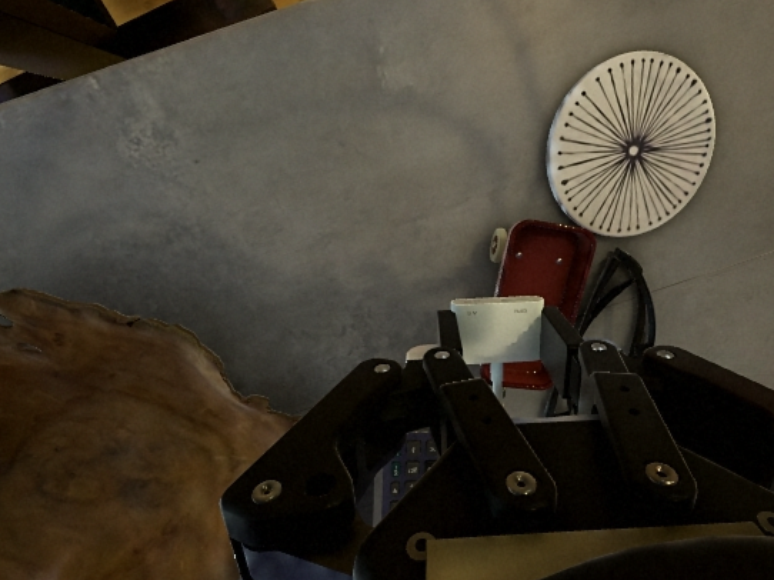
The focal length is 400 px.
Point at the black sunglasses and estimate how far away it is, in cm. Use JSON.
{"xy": [643, 333], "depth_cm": 28.3}
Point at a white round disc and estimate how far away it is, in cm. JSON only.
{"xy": [603, 139], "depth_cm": 23.7}
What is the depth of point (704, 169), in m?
0.250
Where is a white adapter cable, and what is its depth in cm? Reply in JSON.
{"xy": [519, 320], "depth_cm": 16.3}
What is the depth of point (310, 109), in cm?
22.2
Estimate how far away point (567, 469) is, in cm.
8.3
